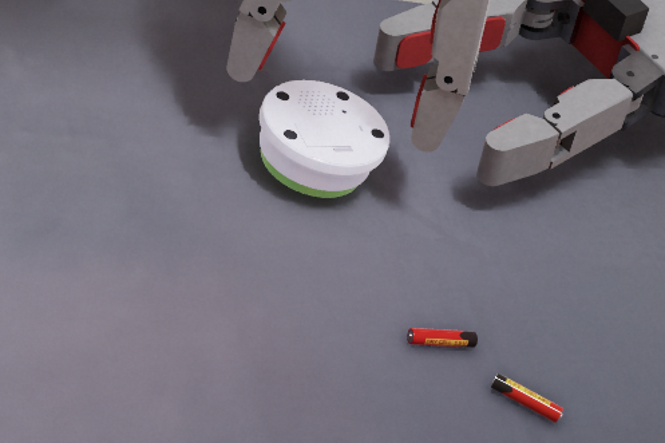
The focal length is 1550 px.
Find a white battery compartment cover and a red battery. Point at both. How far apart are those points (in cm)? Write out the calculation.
White battery compartment cover: pixel (345, 131), depth ≈ 101.8 cm
Red battery: pixel (442, 340), depth ≈ 94.1 cm
Offset across the image ≈ 13.7 cm
Depth offset = 101.8 − 94.1 = 7.7 cm
Distance = √(offset across the image² + depth offset²) = √(13.7² + 7.7²) = 15.7 cm
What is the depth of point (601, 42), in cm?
113.8
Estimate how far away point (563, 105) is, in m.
1.058
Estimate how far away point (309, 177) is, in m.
1.002
